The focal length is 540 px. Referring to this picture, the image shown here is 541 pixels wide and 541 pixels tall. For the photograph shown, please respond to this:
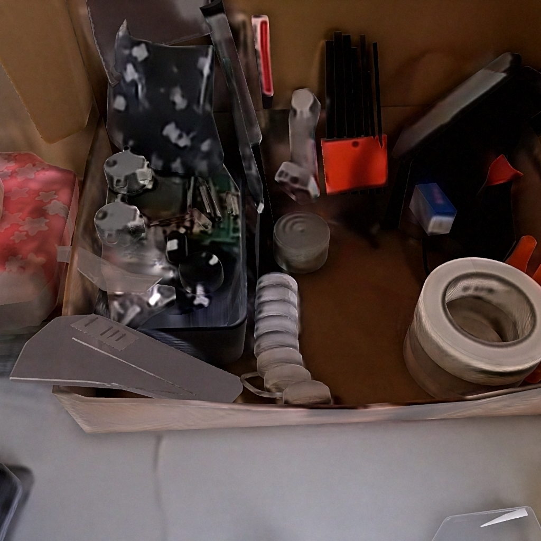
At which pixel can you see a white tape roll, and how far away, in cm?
(521, 358), 28.7 cm

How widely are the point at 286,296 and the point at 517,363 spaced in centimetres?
14.6

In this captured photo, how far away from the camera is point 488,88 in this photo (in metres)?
0.376

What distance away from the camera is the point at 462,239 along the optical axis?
16.18 inches

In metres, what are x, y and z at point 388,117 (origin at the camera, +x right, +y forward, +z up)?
(0.091, 0.418, 0.118)

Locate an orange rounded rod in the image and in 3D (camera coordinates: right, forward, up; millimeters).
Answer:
[521, 252], at (164, 355, 12)

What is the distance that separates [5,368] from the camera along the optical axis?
1.155 ft

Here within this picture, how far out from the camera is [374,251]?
1.406 feet

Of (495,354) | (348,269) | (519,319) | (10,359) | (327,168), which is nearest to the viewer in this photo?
(495,354)

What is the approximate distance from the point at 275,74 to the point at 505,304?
21.9 centimetres

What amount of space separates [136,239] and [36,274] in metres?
0.060

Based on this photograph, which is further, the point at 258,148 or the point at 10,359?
the point at 258,148

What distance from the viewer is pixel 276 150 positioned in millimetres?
435

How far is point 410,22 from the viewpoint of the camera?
0.361 metres

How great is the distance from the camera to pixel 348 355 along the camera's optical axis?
0.366 meters

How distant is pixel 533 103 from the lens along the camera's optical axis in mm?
393

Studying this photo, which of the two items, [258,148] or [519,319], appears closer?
[519,319]

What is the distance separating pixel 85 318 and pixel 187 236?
0.082m

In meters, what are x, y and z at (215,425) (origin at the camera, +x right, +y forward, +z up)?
(-0.032, 0.320, -0.092)

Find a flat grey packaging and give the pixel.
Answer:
(87, 340)
